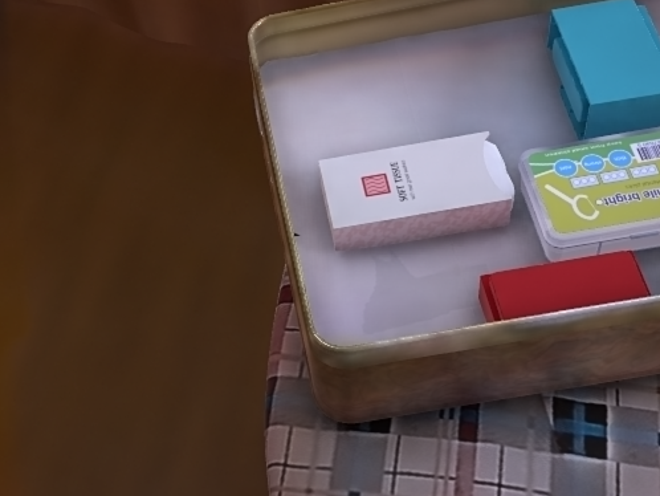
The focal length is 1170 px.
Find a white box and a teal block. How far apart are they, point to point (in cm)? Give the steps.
White box: pixel (468, 186), depth ≈ 52.3 cm
Teal block: pixel (624, 93), depth ≈ 52.6 cm
Offset in the image plane ≈ 8.2 cm
Depth offset = 52.6 − 52.3 = 0.3 cm
Total distance = √(offset in the image plane² + depth offset²) = √(8.2² + 0.3²) = 8.2 cm
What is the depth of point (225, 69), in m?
1.439
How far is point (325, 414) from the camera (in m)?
0.494
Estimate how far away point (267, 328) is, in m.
1.196
